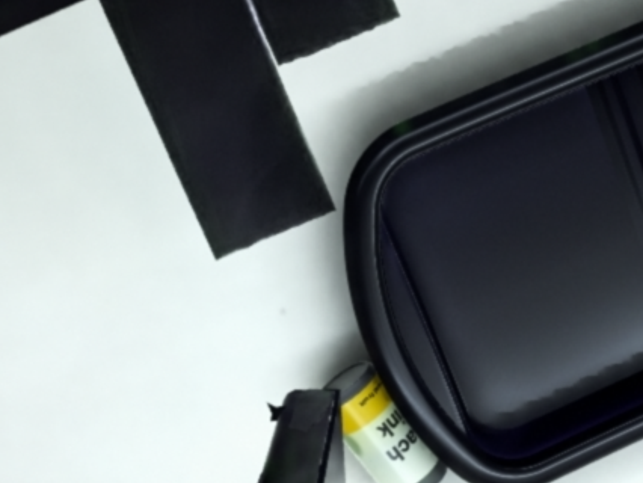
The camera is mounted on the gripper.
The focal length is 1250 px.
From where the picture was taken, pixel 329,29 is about 479 mm away.
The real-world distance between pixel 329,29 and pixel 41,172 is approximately 120 mm.
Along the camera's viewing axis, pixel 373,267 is 460 mm out.
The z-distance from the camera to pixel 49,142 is 473 mm.
